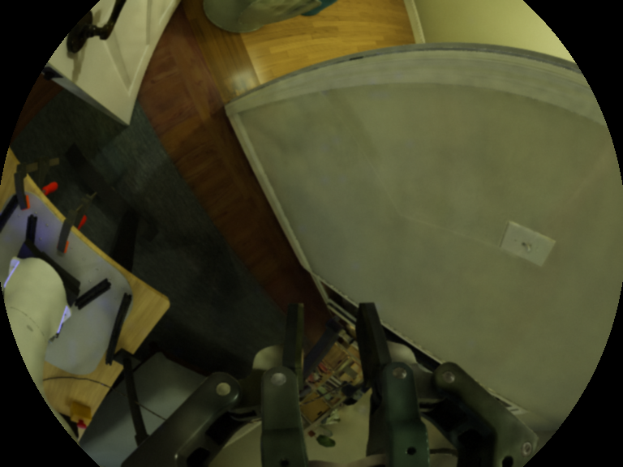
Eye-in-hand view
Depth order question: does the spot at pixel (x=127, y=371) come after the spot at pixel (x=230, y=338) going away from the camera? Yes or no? No
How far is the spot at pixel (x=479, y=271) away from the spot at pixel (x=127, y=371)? 100.7 cm
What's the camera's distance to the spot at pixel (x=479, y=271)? 46.5 cm
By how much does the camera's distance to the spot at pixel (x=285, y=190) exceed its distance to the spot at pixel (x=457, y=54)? 91.1 cm
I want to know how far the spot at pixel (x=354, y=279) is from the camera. 118.0 cm
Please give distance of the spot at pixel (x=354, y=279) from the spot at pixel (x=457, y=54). 111.5 cm
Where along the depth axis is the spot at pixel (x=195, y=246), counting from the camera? 118.8 cm
